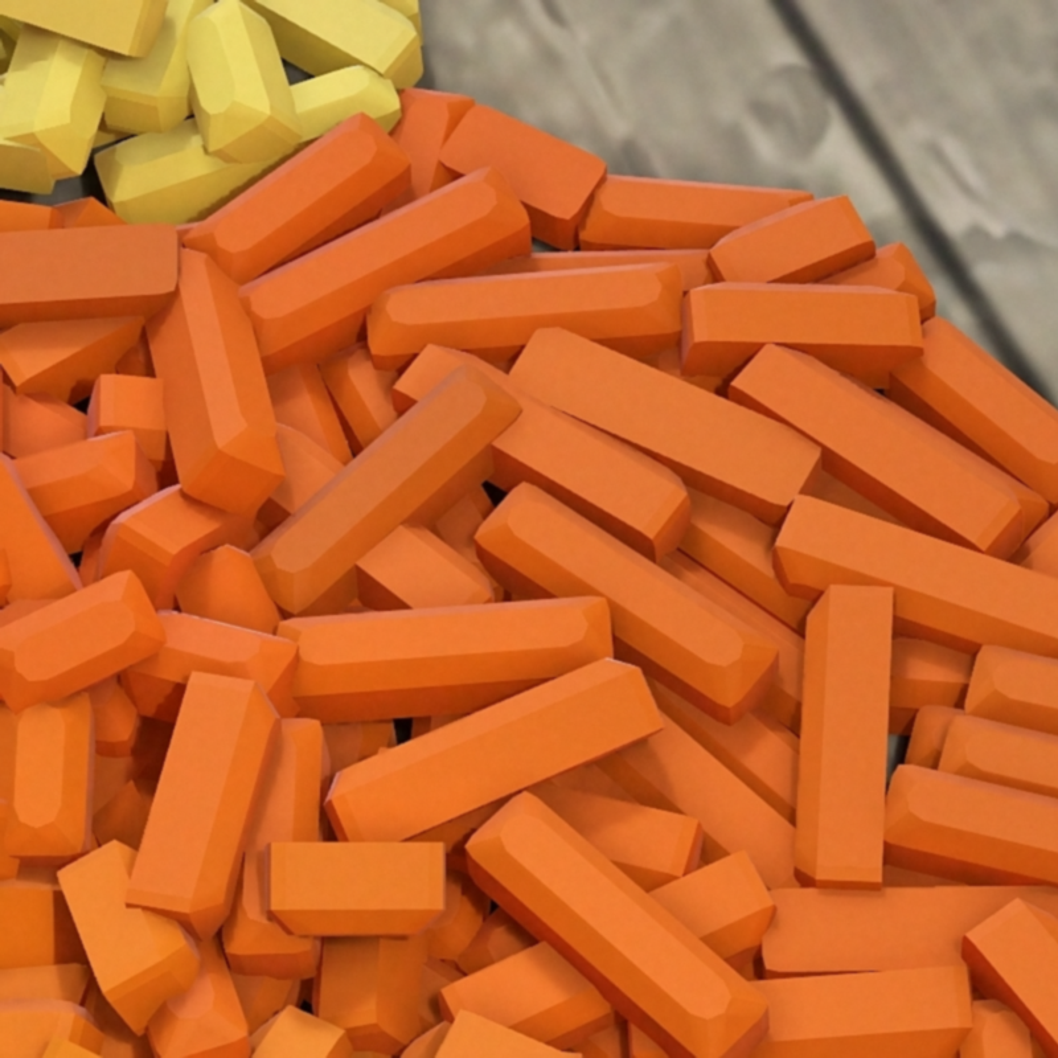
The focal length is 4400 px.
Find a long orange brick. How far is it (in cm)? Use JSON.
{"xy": [365, 509], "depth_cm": 38.0}
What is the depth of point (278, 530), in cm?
38.1
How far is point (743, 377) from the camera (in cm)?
39.0
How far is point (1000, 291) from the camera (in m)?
0.41
